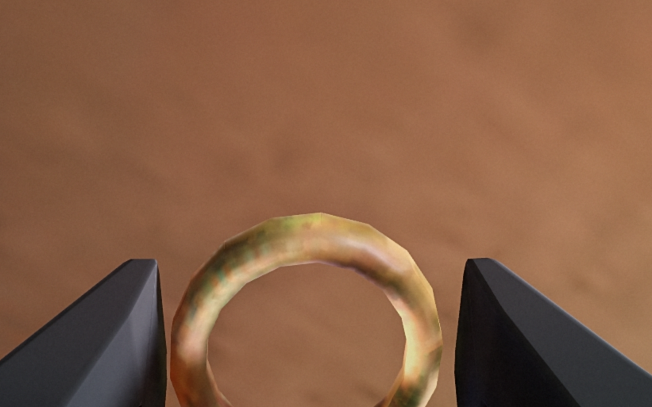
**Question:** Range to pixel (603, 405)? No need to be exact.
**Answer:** 7 cm

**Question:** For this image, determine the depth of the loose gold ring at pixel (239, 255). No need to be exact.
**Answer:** 10 cm

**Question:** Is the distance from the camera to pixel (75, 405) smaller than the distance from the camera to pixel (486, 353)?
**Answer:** Yes

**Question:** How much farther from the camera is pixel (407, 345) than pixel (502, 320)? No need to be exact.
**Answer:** 2 cm

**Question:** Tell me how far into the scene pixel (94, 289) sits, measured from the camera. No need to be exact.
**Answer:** 9 cm

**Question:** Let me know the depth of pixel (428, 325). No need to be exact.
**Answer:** 10 cm

